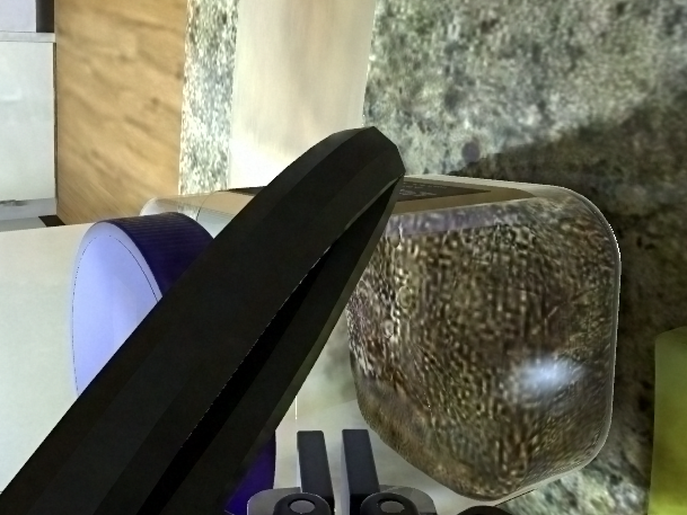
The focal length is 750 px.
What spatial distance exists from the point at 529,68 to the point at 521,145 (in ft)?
0.103

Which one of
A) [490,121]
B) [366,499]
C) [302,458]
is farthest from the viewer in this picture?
[490,121]

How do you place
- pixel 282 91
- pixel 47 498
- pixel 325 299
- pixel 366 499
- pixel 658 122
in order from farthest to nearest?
pixel 282 91 > pixel 658 122 > pixel 366 499 > pixel 325 299 > pixel 47 498

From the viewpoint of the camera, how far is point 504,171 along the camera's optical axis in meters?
0.325

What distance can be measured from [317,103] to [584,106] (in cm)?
31.8

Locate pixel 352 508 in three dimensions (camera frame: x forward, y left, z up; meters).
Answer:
(0.166, -0.002, -0.055)

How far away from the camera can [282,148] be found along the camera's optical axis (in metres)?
0.630

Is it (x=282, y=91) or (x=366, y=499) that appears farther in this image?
(x=282, y=91)

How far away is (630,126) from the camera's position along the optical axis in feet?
0.906

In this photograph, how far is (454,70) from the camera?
0.341 metres

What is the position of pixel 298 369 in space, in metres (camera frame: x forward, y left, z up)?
(0.058, 0.004, -0.009)

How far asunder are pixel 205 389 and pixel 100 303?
8.36 inches

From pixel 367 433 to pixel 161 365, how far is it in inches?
6.28

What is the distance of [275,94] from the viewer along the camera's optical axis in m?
0.628

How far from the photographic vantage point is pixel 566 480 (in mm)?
320

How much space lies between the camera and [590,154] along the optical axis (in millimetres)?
291

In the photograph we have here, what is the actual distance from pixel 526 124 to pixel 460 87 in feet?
0.133

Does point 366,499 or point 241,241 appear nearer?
point 241,241

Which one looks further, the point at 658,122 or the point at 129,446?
the point at 658,122

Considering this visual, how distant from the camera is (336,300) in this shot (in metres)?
0.061

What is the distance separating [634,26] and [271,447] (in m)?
0.191

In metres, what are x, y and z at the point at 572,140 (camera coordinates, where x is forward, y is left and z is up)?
(0.296, -0.087, 0.045)

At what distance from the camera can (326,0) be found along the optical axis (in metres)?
0.556
